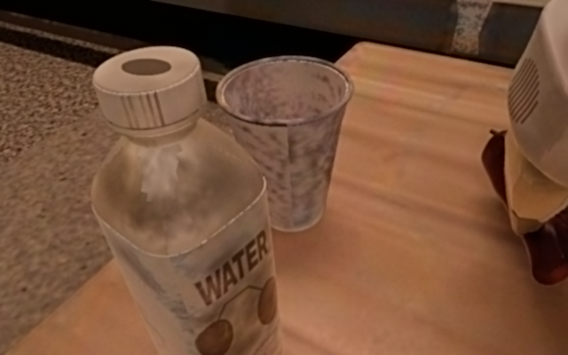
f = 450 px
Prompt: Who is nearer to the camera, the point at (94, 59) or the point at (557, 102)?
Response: The point at (557, 102)

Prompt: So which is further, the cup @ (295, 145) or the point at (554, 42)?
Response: The cup @ (295, 145)

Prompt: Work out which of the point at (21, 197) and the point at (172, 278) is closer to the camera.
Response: The point at (172, 278)

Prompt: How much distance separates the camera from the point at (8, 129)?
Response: 1409 millimeters

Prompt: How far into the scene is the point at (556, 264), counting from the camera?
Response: 274 millimeters

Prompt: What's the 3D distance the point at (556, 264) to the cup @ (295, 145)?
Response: 178 millimeters

